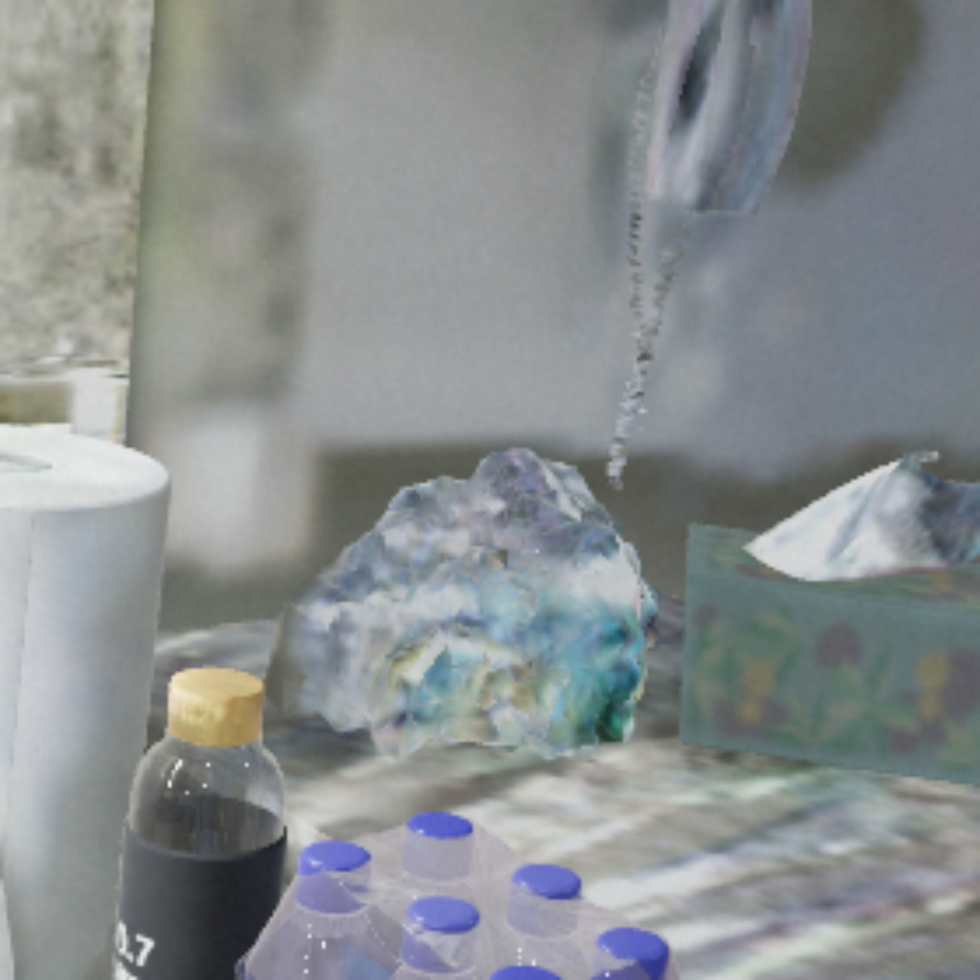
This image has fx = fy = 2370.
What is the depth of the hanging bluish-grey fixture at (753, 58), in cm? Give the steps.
Real size ≈ 5.8 cm
Edge pixels: (717, 53), (804, 67)
Size in pixels = √((804 - 717)² + (67 - 53)²) = 88 px
Distance from the camera = focal length × real size / size in pixels = 2370 × 5.8 / 88 = 156.2 cm
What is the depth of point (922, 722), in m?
1.37
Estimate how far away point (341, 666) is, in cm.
127.9
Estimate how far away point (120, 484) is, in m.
1.16
